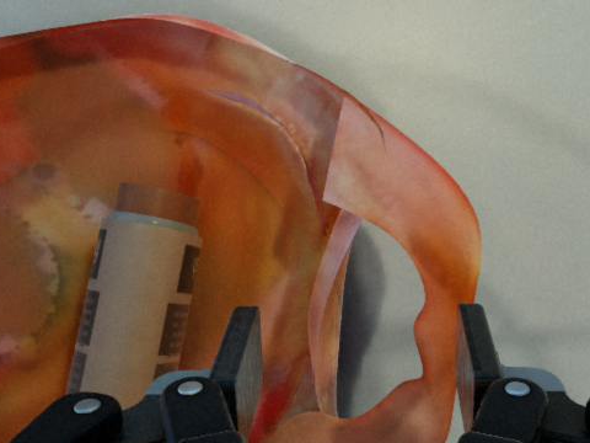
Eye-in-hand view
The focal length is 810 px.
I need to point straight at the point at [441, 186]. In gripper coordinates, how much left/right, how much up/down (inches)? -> Right: 1.0 in / up: 0.9 in.
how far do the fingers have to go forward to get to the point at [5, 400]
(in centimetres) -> 6.5 cm.
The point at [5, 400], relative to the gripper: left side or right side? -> Left.
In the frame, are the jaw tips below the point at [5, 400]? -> No.
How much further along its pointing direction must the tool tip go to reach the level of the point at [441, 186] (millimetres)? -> 54 mm.
